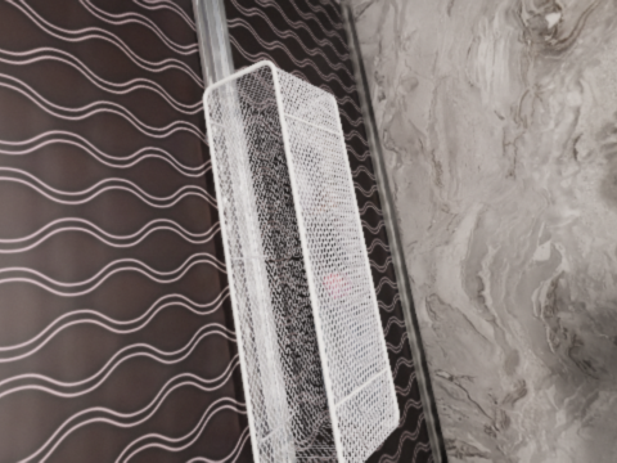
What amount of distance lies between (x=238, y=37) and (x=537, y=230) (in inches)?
22.03

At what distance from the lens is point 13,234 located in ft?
0.762

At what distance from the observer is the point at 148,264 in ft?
0.993

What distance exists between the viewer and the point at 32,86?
259 millimetres

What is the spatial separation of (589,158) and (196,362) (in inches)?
23.42

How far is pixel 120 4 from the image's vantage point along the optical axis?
331 mm

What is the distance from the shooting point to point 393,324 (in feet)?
2.041

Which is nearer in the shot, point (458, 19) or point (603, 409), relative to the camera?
point (603, 409)

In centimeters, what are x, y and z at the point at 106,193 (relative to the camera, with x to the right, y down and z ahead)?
(-19.9, -3.7, 28.6)

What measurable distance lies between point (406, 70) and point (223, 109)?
1.438 feet

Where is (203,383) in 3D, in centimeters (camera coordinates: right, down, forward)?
(-11.4, 16.5, 32.0)

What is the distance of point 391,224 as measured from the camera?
662 mm

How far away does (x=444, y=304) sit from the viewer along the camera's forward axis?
0.575m

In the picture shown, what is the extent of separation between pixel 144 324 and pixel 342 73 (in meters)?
0.643

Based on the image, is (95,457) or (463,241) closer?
(95,457)

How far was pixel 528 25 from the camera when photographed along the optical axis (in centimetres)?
48.2

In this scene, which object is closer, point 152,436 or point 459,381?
point 152,436
